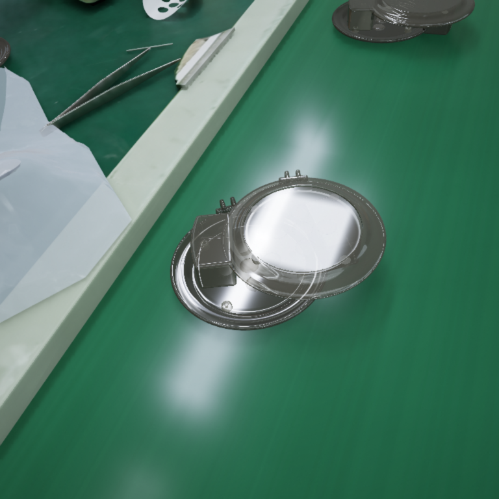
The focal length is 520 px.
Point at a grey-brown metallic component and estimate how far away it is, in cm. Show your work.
Pixel: (303, 239)
Endpoints: (194, 221), (385, 246)
Span in the image = √((385 - 194)² + (246 - 221)²) = 193 px
Actual span ≈ 10.8 cm
Depth = focal length · actual span / span in the image = 520 · 10.8 / 193 = 29.1 cm
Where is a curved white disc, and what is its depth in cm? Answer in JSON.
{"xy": [155, 15], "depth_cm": 50.9}
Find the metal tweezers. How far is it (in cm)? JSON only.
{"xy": [79, 108], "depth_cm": 39.8}
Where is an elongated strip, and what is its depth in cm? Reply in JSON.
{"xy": [191, 58], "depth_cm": 44.0}
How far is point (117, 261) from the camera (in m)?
0.31
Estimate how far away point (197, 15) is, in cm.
50.3
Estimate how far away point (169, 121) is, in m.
0.38
